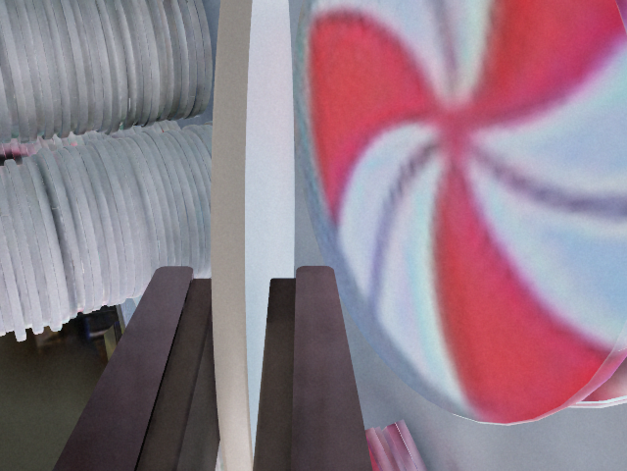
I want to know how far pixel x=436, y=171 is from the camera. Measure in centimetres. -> 12.1 cm.
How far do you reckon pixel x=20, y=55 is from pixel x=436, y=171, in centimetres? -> 33.1 cm.
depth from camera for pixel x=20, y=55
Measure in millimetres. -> 381 mm.
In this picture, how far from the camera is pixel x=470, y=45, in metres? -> 0.106 m.
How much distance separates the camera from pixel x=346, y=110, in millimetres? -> 144 mm.
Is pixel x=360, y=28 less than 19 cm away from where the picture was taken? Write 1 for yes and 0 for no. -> 1
